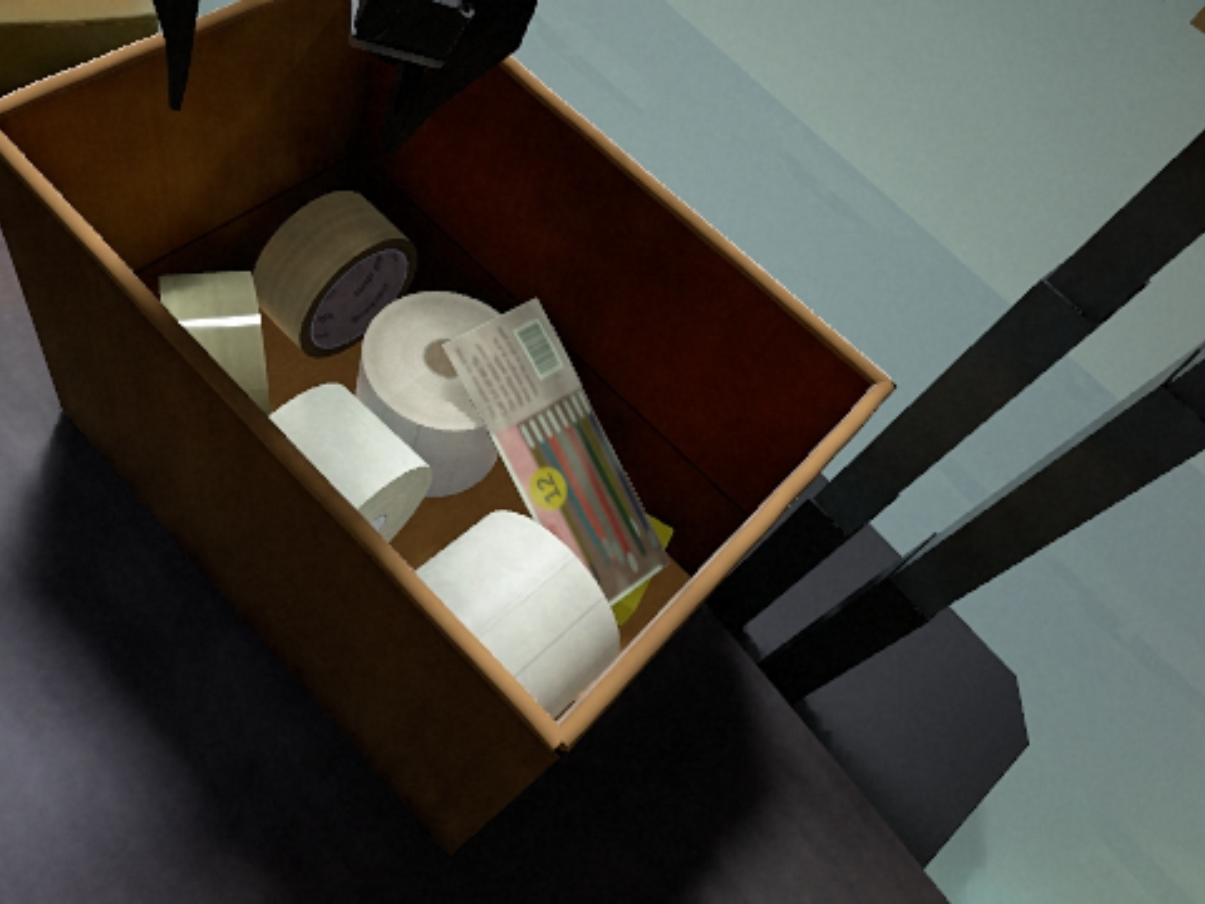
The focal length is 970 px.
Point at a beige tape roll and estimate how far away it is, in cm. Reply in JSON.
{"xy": [325, 285], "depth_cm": 55.9}
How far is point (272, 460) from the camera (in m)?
0.355
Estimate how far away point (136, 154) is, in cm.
47.1
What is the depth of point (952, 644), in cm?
123.8
